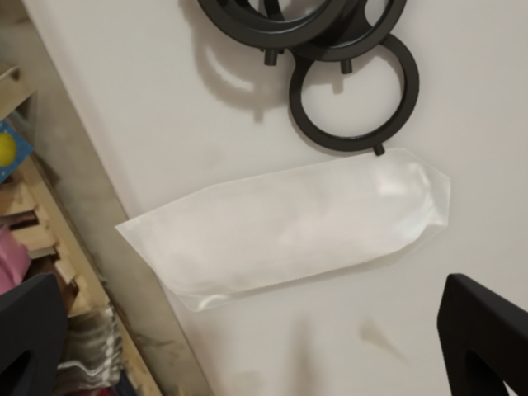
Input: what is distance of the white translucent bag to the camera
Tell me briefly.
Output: Somewhere near 232 mm.
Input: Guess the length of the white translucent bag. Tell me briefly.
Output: Around 153 mm, longest side.
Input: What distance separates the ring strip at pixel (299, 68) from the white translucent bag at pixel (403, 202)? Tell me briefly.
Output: Straight line: 77 mm.
